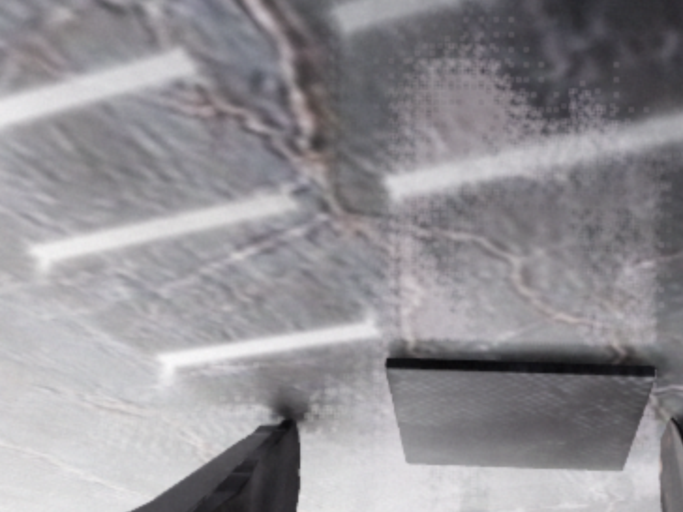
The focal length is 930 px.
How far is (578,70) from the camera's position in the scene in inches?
3.02

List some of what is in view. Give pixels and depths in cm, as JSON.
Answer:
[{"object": "small dark grey tile", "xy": [475, 404], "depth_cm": 13.1}]

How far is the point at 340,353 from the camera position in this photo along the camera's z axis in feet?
0.42

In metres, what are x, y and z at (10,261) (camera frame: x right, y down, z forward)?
(-0.038, 0.001, 0.116)

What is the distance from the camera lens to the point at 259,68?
8.2 centimetres

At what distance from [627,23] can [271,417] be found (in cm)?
9.6

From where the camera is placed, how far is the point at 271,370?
13.5 centimetres

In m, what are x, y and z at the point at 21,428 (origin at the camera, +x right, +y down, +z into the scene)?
(-0.053, 0.029, 0.165)

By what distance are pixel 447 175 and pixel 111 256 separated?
0.04 m

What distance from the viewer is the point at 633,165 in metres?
0.09

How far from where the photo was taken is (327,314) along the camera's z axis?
4.66 inches

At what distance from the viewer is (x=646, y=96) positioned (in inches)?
3.07

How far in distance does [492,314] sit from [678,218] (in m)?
0.03

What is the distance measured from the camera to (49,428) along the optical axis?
163mm
